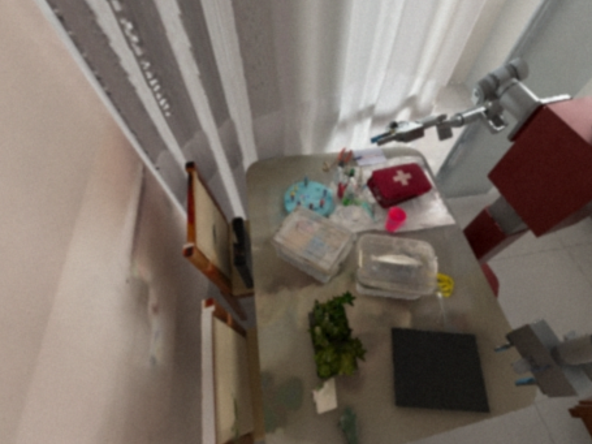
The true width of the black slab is 0.268 meters.
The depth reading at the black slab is 0.818 meters.
